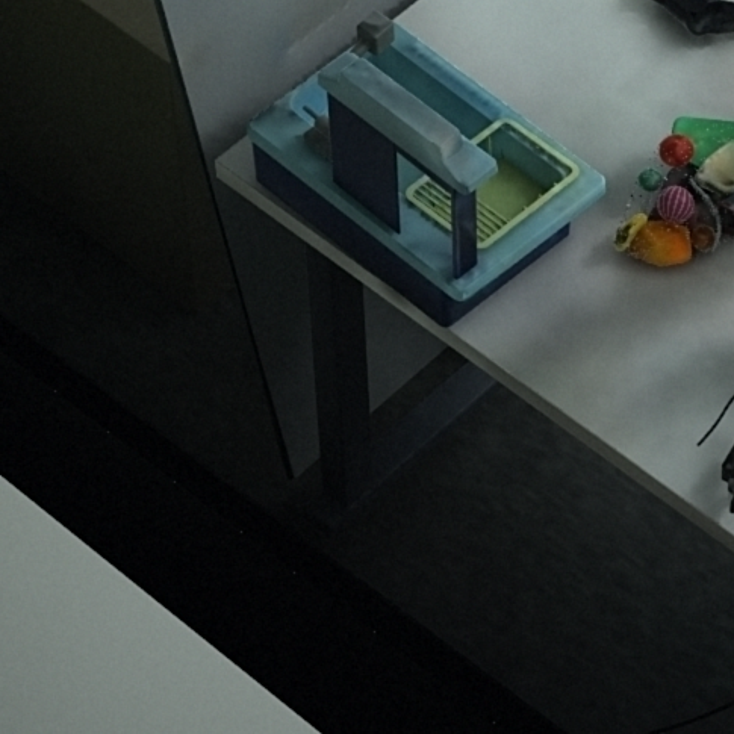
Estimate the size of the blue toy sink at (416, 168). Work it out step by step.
True size ≈ 38.1 cm
Edge pixels: (305, 80), (534, 261)
Apparent size = √((534 - 305)² + (261 - 80)²) = 292 px
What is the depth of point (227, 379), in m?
5.35
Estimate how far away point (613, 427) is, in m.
4.32
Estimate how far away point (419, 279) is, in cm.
438.4
